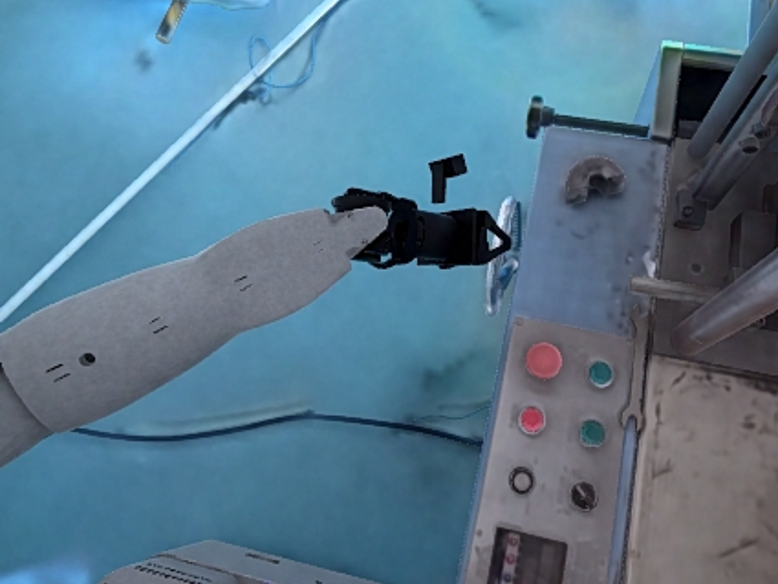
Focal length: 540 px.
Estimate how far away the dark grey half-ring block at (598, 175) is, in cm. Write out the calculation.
Real size ≈ 7.2 cm
Edges: (565, 184), (622, 170)
Size in the image = √((622 − 565)² + (184 − 170)²) = 59 px
Depth = focal length × real size / size in the image = 540 × 7.2 / 59 = 65.9 cm
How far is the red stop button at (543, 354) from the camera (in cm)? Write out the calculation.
Real size ≈ 4.0 cm
Edges: (543, 342), (543, 378)
Size in the image = 378 − 342 = 36 px
Depth = focal length × real size / size in the image = 540 × 4.0 / 36 = 60.0 cm
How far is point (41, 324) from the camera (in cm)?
42.5
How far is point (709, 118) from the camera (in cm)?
61.0
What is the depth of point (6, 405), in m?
0.408
